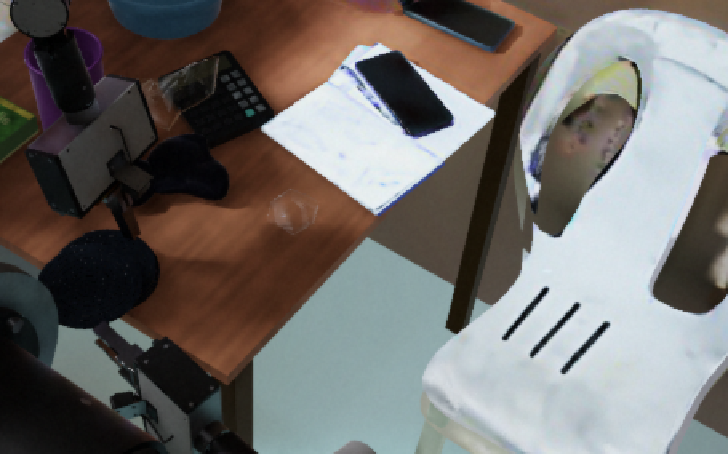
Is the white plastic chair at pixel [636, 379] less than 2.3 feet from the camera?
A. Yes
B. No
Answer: B
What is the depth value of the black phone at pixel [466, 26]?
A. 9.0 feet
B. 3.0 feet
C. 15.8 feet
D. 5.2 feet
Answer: D
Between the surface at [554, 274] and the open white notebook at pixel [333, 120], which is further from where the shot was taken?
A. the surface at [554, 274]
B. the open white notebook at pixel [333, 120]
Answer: A
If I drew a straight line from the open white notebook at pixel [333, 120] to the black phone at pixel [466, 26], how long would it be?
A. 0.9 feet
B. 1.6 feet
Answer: A
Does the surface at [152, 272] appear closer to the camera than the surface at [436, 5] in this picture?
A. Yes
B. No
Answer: A
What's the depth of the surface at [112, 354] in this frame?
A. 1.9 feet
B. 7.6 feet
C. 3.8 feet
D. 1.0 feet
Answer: C
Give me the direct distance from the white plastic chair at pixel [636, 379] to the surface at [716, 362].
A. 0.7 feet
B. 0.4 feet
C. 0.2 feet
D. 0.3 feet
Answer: B
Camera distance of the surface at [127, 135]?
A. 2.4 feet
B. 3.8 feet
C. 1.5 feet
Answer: B
